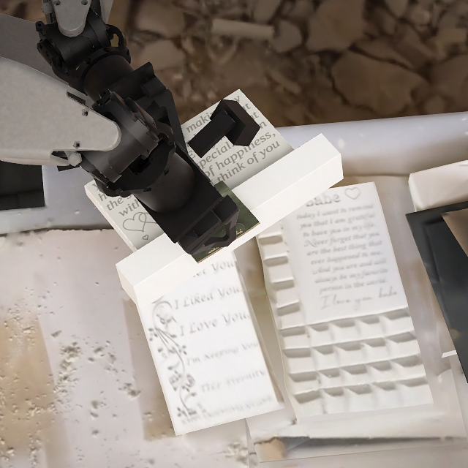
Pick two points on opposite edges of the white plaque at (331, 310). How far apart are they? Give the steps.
True span ~ 15.0 cm
Endpoints: (274, 326), (404, 292)
Span in the image = sqrt((404 - 274)**2 + (326 - 292)**2) = 134 px
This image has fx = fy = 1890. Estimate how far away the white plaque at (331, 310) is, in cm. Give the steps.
Depth = focal length * true span / span in the image = 1890 * 15.0 / 134 = 211.6 cm
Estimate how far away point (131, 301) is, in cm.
208.6
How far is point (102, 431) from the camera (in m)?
2.007
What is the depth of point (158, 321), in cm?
199.7
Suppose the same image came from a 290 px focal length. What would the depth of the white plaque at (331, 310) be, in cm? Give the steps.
Depth = focal length * true span / span in the image = 290 * 15.0 / 134 = 32.5 cm
